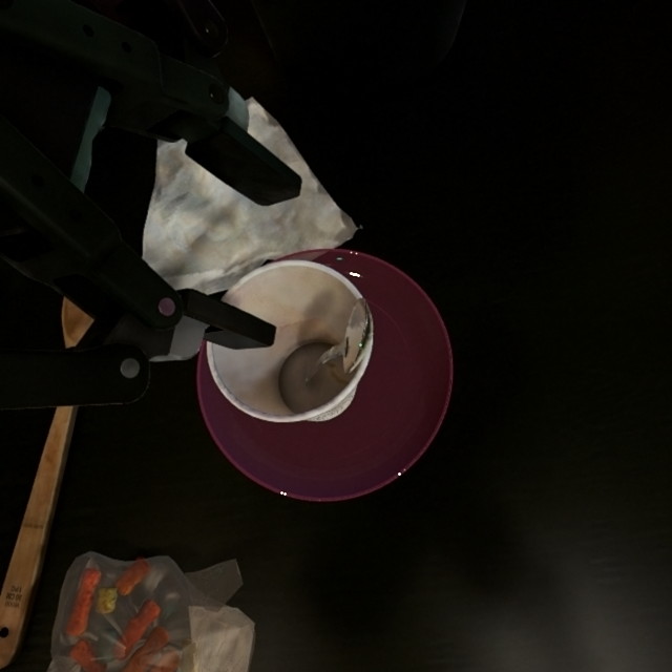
Out of the spot at pixel (x=1, y=518) and the spot at pixel (x=294, y=302), the one further from the camera is the spot at pixel (x=1, y=518).
The z-distance from the camera to the spot at pixel (x=438, y=533) is 12.4 inches.
The estimated depth of the wooden spoon at pixel (x=11, y=633) from the camera is 12.4 inches.
As the crow flies, the spot at pixel (x=222, y=263) to the wooden spoon at pixel (x=11, y=633) is 11.8 inches.
The z-distance from the camera to the spot at pixel (x=268, y=664) is 11.9 inches.
In camera coordinates, the spot at pixel (x=647, y=339) has a depth of 13.3 inches.
